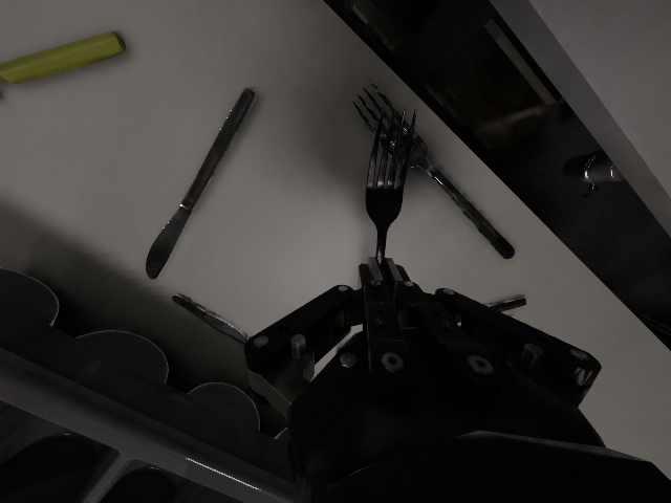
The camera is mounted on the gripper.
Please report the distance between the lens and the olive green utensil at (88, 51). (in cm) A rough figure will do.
17 centimetres
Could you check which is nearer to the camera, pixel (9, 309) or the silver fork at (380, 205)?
the silver fork at (380, 205)
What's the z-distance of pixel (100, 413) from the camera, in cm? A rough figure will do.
17 centimetres
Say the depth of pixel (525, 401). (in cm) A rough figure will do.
6 centimetres
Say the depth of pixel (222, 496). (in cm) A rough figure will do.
26 centimetres
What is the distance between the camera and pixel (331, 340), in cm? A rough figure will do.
11 centimetres
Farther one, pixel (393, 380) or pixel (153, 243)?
pixel (153, 243)
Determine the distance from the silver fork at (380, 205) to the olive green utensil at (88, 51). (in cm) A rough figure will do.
25 centimetres
